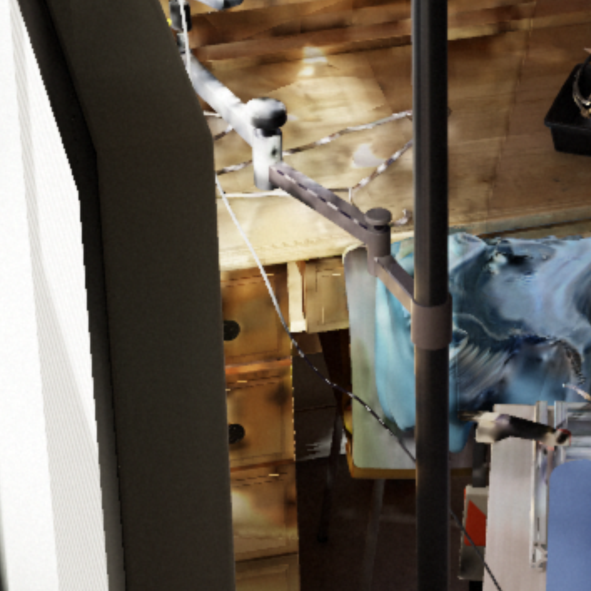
Query: What is the true 3D distance from the spot at pixel (421, 421) to the spot at pixel (2, 47)? Tell me briefly.
Result: 0.8 m or so.
Query: what's the real distance the spot at pixel (336, 433) to the spot at pixel (546, 389)
Answer in a sentence.
Result: I get 0.8 m.
Query: Quick one: the spot at pixel (546, 389) nearer the lens than the spot at pixel (336, 433)? (yes/no)
Result: Yes
